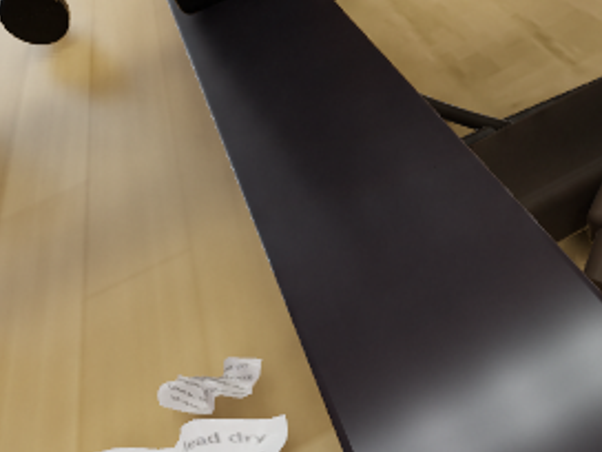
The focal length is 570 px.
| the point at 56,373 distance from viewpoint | 303 millimeters |
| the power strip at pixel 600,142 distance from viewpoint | 205 millimeters |
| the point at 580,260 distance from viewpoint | 215 millimeters |
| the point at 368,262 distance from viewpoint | 148 millimeters |
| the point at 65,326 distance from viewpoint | 321 millimeters |
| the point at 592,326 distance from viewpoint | 112 millimeters |
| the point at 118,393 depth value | 279 millimeters |
